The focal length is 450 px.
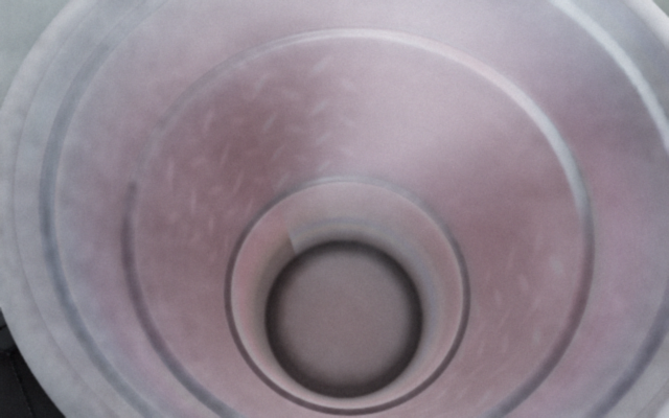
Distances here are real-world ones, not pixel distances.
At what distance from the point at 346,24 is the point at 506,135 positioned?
0.043 meters

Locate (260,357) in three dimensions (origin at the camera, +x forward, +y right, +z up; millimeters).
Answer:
(137, -22, -45)

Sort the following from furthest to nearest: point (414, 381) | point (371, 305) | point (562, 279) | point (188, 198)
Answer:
point (371, 305) > point (414, 381) > point (188, 198) > point (562, 279)

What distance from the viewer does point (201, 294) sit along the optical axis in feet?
0.361

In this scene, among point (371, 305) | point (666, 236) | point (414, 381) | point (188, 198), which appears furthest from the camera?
point (371, 305)

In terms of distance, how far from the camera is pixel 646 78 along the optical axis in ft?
0.227

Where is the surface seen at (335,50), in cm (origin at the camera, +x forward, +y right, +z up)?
(10.4, 0.0, 3.6)

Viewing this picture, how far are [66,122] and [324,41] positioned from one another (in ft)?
0.186

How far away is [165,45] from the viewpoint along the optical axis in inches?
3.24

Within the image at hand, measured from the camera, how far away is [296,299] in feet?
0.557

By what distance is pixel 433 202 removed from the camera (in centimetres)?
13.9

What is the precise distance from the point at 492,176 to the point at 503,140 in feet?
0.036

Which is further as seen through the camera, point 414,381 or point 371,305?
point 371,305

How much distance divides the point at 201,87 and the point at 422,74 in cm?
5.0

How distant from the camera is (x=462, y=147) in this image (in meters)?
0.115

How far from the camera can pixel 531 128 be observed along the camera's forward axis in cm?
9.3

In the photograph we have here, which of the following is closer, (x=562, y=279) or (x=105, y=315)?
(x=105, y=315)

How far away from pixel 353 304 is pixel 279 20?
0.107 meters

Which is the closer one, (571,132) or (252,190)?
(571,132)

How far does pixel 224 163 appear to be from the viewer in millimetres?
114

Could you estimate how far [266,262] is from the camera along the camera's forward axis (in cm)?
16.1

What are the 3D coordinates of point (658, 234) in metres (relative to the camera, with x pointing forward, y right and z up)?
(0.063, 0.045, -0.004)

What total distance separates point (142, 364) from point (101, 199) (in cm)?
2.9
